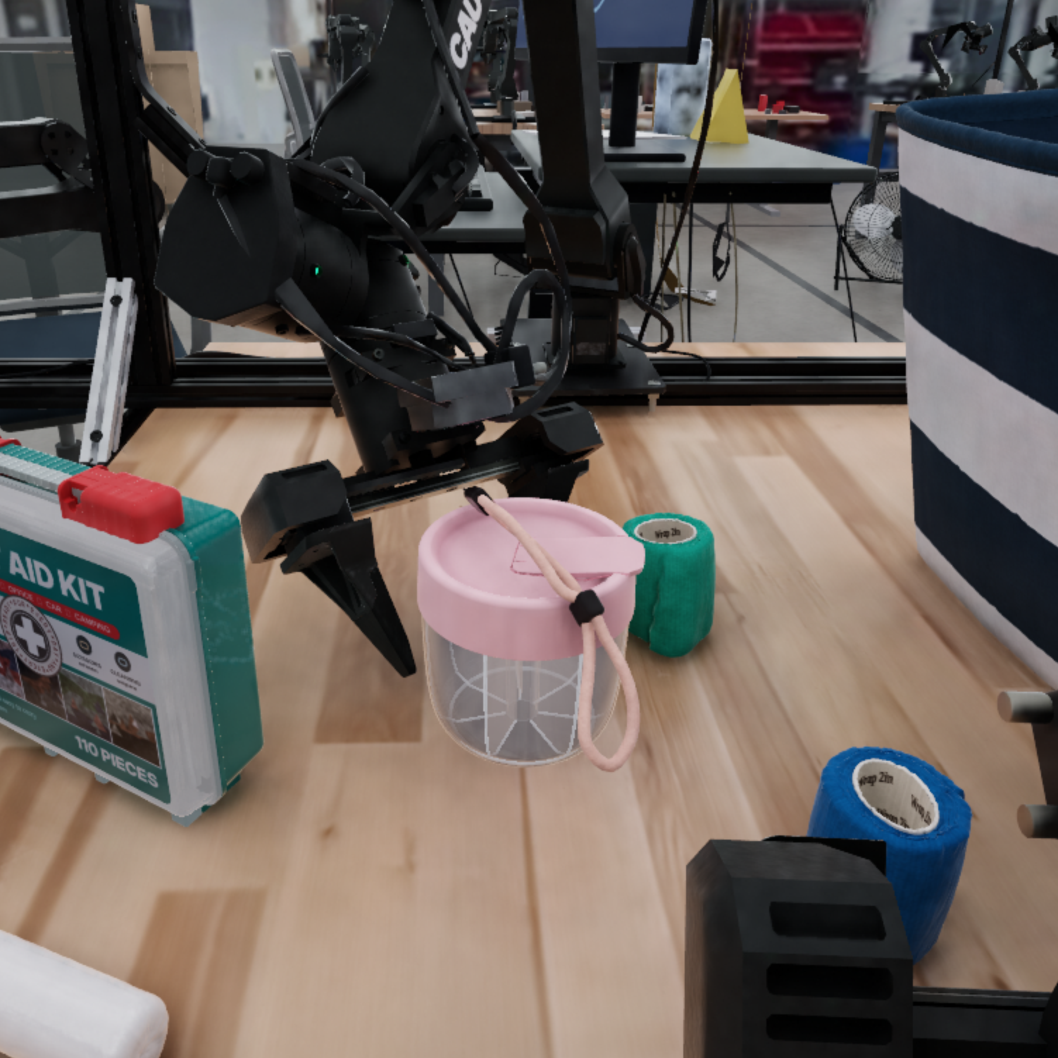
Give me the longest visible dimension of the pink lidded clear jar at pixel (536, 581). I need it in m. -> 0.115
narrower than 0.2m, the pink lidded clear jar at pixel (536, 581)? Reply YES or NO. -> YES.
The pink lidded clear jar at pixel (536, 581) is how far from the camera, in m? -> 0.360
